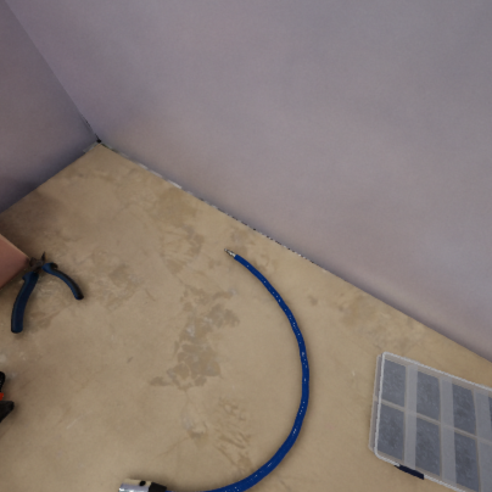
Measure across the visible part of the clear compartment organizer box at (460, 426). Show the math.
Physical size ≈ 15.0 cm
Edge pixels: (440, 484), (477, 383)
Apparent size = sqrt((477 - 440)^2 + (484 - 383)^2) = 108 px
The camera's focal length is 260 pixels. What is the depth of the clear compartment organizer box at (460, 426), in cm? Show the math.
Distance from the camera = focal length * physical size / apparent size = 260 * 15.0 / 108 = 36.1 cm
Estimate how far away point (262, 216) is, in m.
0.541
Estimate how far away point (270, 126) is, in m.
0.339
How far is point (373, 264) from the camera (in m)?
0.447
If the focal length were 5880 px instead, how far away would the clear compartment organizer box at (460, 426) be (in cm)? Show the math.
Distance from the camera = focal length * physical size / apparent size = 5880 * 15.0 / 108 = 816.7 cm
